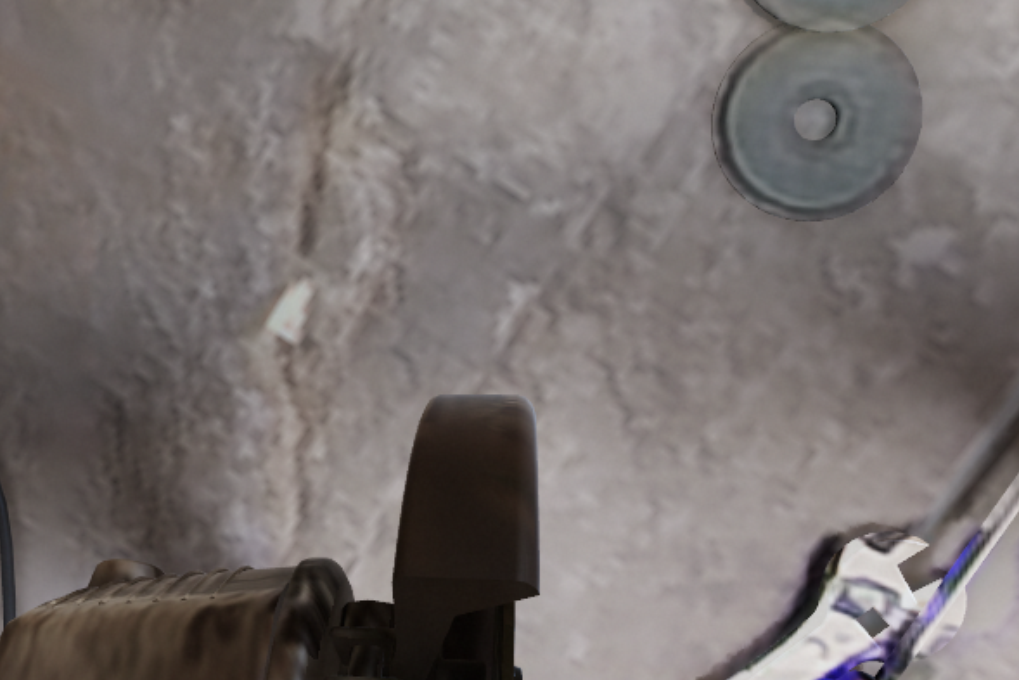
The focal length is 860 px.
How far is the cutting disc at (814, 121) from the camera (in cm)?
32.8
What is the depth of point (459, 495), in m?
0.111
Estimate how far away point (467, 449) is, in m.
0.119
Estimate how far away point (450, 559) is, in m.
0.103
